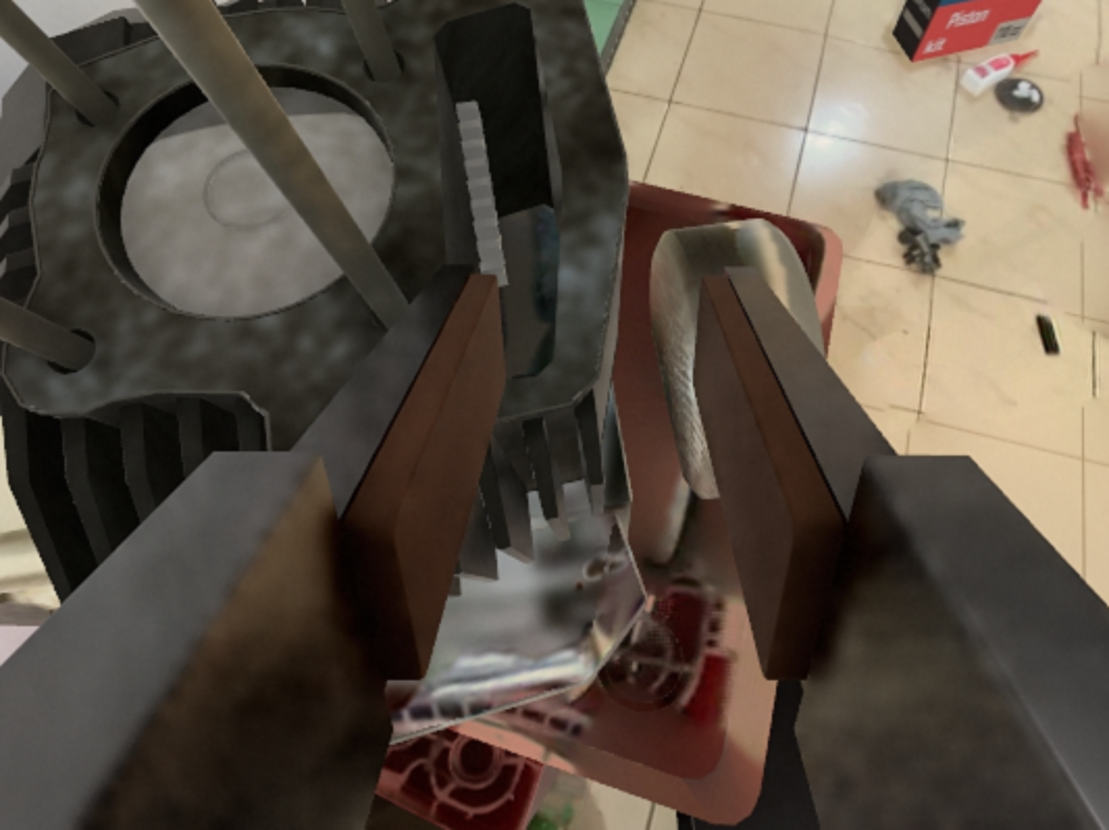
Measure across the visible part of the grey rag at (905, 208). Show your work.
Actual size ≈ 19.2 cm
Endpoints: (883, 183), (944, 253)
Size in pixels = √((944 - 883)² + (253 - 183)²) = 93 px
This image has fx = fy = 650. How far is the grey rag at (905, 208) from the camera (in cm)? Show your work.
Distance = focal length · actual size / size in pixels = 650 · 19.2 / 93 = 134.2 cm
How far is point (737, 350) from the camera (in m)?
0.06
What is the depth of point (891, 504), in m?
0.03
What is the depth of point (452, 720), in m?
0.21
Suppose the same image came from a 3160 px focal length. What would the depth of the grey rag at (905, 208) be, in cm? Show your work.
Distance = focal length · actual size / size in pixels = 3160 · 19.2 / 93 = 652.4 cm
